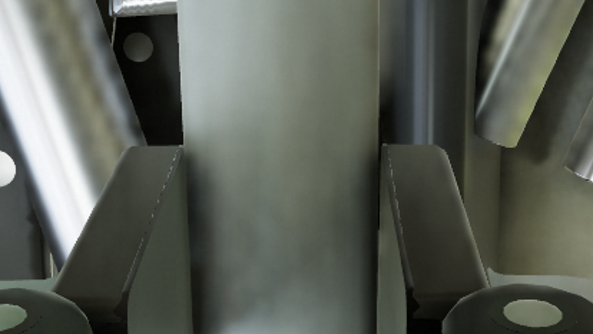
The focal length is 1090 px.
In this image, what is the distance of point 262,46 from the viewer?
10.7cm

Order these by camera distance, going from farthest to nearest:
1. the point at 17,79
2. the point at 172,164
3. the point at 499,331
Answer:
the point at 17,79 → the point at 172,164 → the point at 499,331

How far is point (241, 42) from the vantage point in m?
0.107

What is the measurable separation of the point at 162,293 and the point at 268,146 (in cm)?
2.0

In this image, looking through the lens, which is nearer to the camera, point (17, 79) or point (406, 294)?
point (406, 294)

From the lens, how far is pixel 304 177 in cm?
11.0

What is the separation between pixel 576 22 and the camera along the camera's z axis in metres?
0.217

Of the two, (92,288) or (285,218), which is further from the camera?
(285,218)

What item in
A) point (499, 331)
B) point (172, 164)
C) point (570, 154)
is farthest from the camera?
point (570, 154)

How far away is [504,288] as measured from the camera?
0.247 ft

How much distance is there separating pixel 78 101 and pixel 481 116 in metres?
0.073

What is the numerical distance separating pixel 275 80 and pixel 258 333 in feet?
0.088

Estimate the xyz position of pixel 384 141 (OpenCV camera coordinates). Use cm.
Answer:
(1.7, -0.5, 21.4)

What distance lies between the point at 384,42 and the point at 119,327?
0.138 m

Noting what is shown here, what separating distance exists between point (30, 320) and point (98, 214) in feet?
0.080

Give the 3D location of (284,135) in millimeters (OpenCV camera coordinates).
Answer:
(-1, -3, 109)

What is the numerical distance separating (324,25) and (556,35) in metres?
0.103

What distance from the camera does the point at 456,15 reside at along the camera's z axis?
0.190 meters

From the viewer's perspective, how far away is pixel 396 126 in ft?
0.671

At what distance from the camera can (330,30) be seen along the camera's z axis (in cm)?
10.6

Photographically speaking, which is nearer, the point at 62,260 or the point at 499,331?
the point at 499,331

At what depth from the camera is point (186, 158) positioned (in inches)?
4.40

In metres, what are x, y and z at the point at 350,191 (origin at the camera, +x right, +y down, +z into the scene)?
(0.005, 0.002, 0.111)
